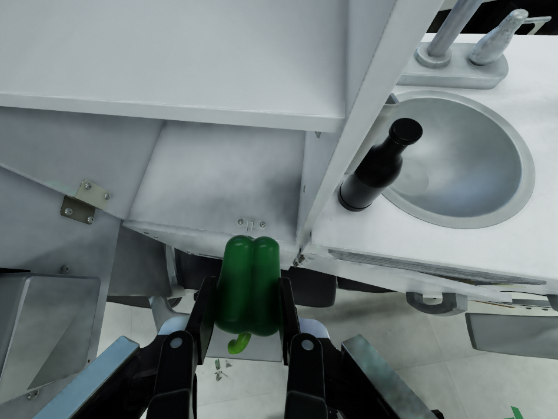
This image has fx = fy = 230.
| left/right shift for the dark bottle located at 388,154 | right 0.089 m |
| end effector to the dark bottle located at 388,154 axial | 0.031 m |
